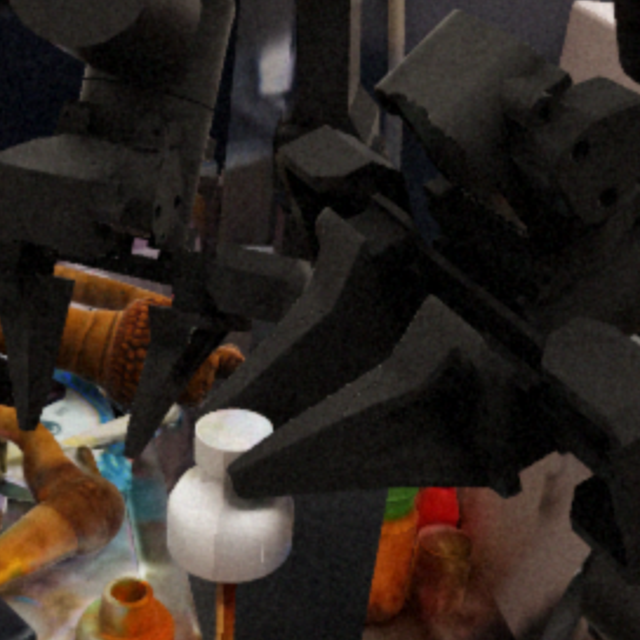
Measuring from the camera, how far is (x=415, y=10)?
1.495 metres

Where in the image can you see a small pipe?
[64,521]

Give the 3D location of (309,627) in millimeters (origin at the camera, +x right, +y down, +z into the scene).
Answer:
(-10, 285, 1141)

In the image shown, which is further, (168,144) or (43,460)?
(43,460)

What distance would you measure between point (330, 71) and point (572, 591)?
48.1 cm

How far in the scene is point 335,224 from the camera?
37.6cm

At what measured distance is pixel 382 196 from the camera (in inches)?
15.35

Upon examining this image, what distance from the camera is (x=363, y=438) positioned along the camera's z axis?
1.116 feet

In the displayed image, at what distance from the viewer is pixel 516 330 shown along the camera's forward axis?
0.337 m

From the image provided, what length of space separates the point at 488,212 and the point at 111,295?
603 mm

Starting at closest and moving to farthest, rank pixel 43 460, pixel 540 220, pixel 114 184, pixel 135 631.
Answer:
pixel 540 220
pixel 114 184
pixel 135 631
pixel 43 460

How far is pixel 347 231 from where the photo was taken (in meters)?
0.371

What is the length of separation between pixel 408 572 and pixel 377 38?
0.705 metres

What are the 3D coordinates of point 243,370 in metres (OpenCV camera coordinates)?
(-0.022, 0.015, 0.364)

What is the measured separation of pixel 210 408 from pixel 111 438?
399 millimetres

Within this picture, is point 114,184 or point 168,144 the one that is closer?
point 114,184

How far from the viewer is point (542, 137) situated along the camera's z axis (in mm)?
304

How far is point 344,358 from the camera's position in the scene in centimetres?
37.8
